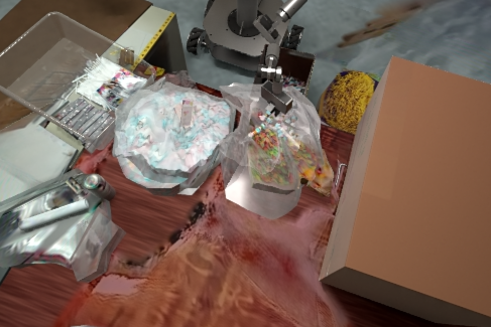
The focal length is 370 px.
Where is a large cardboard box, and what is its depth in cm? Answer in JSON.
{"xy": [421, 243], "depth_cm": 100.2}
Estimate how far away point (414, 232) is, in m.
1.015
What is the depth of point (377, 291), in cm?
117.1
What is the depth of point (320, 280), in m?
1.416
